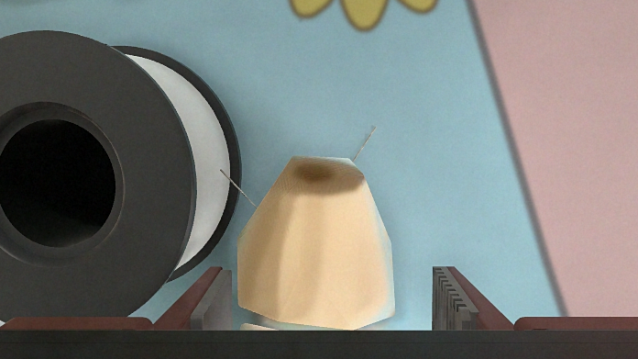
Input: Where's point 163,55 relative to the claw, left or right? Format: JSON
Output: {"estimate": "left"}
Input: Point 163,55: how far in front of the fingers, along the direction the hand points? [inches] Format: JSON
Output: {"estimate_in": 1.3}
